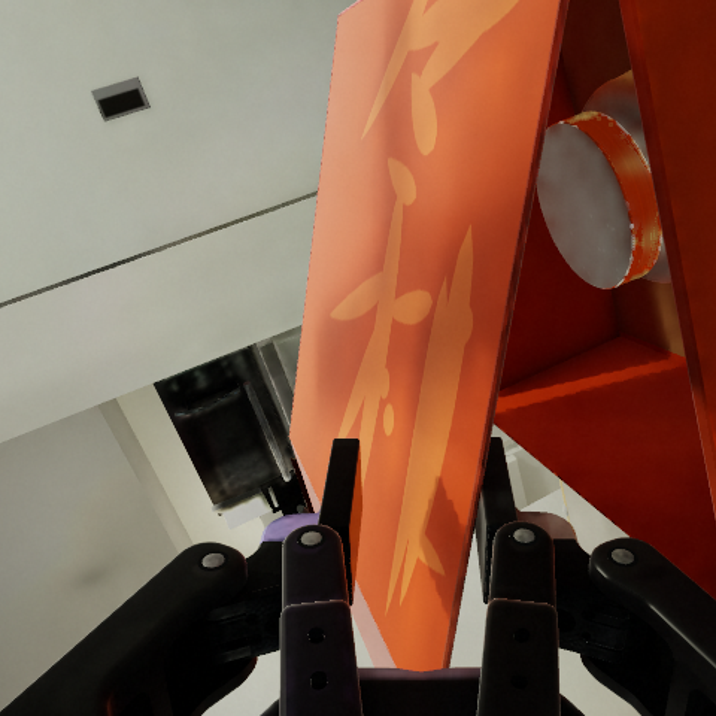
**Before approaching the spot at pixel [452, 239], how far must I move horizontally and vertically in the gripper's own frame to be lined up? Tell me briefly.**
Move 0.3 in right and 2.2 in up.

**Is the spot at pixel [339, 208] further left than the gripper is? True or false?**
True.

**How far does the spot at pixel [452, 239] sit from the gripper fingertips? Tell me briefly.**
The gap is 2.4 in.

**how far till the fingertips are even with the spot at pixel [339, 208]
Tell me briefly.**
About 5.5 in along the axis.

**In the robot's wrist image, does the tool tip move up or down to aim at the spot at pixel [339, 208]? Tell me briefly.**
Up, toward the spot at pixel [339, 208].

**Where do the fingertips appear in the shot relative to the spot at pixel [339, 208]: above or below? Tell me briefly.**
The fingertips appear below the spot at pixel [339, 208] in the shot.

